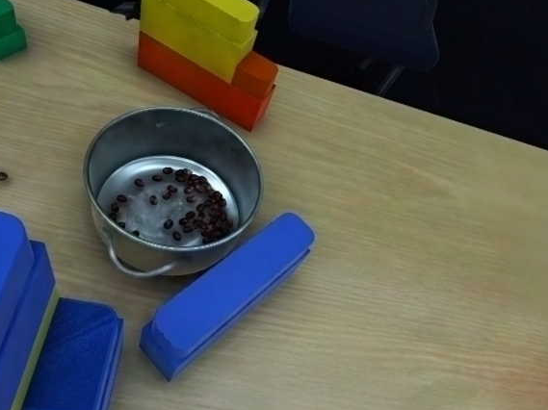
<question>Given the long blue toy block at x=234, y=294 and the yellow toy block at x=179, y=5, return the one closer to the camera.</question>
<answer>It looks like the long blue toy block is nearer.</answer>
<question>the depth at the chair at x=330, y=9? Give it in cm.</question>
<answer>About 115.0 cm.</answer>
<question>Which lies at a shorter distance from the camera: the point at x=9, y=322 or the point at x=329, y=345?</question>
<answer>The point at x=9, y=322, it seems.</answer>
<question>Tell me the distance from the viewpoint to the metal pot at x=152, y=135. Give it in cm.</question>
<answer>34.3 cm from the camera.</answer>
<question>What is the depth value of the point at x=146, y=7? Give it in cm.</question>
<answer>It's roughly 37.1 cm from the lens.</answer>
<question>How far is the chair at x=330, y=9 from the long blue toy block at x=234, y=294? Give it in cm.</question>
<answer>The distance is about 105.6 cm.</answer>
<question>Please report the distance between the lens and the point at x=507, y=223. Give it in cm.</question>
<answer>Close to 45.8 cm.</answer>
